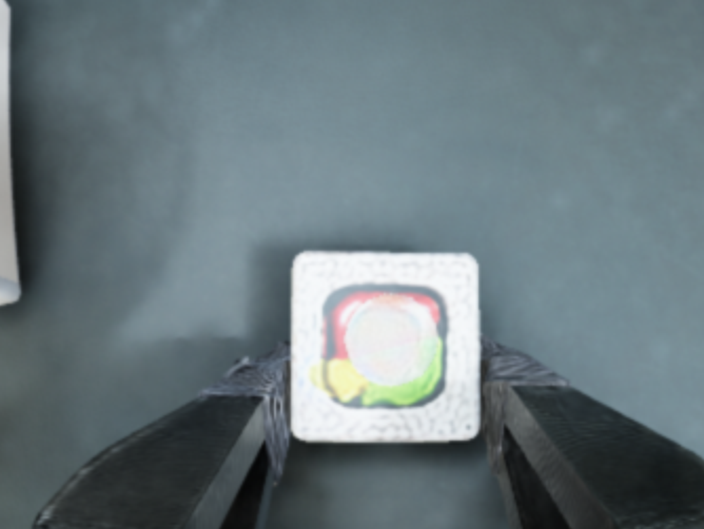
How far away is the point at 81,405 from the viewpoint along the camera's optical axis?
15.7cm

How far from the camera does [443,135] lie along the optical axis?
0.168 m

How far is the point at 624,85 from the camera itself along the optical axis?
17.0cm

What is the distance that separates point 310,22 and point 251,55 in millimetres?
19

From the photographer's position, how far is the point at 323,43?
6.87 inches

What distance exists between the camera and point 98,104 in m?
0.173

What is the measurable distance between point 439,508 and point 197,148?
10.7cm

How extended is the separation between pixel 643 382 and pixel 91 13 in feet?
0.594

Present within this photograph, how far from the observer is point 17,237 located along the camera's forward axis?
166 mm

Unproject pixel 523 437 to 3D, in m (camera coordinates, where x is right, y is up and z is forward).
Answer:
(0.029, -0.030, 0.112)

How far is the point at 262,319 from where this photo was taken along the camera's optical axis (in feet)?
0.525

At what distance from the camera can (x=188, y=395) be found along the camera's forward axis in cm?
15.7

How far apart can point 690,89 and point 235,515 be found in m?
0.158

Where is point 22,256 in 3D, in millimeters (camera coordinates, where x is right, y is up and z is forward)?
(-87, 1, 165)

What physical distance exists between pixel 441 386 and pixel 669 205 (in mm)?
82

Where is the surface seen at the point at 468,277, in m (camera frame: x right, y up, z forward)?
(0.023, -0.003, 0.134)

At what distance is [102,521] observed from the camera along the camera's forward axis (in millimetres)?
77
